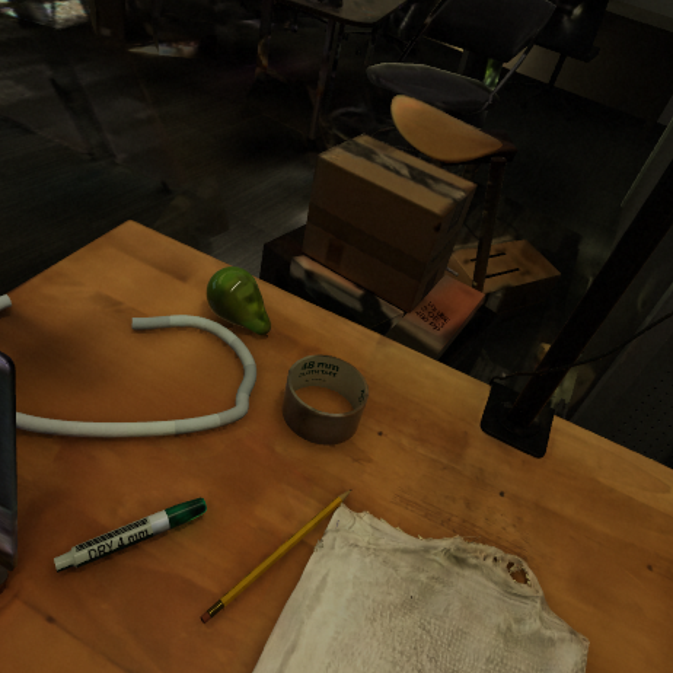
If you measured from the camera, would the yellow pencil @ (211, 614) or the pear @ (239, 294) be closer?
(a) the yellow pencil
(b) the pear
(a) the yellow pencil

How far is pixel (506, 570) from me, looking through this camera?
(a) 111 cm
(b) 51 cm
(b) 51 cm

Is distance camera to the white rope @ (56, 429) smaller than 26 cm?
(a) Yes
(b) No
(b) No

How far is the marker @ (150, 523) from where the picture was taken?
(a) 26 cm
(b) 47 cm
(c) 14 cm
(b) 47 cm

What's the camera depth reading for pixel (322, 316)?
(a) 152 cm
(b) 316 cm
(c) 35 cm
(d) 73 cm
(d) 73 cm

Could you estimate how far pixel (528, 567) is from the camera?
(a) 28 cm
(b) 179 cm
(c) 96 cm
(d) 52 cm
(d) 52 cm

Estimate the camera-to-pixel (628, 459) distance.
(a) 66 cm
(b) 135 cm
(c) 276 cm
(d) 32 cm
(a) 66 cm

